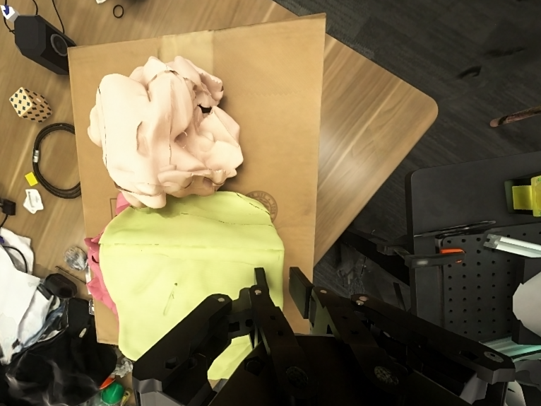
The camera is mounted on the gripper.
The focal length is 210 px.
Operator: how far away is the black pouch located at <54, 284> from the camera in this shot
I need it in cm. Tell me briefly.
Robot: Approximately 51.1 cm.
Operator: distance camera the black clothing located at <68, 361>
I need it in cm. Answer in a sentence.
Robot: The depth is 47.1 cm.
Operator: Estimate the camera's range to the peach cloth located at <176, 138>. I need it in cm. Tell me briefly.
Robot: Approximately 22.8 cm.
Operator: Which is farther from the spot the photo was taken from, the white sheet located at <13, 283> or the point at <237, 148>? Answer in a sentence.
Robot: It's the white sheet located at <13, 283>.
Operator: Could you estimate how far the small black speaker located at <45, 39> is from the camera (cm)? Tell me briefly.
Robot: Maybe 43.7 cm.
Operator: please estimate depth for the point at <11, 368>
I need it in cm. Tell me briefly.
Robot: Roughly 44.2 cm from the viewpoint.
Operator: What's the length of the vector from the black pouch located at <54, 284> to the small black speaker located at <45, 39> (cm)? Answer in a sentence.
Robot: That's roughly 64.9 cm.
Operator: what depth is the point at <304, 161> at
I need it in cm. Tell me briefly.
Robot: Depth: 28.5 cm.
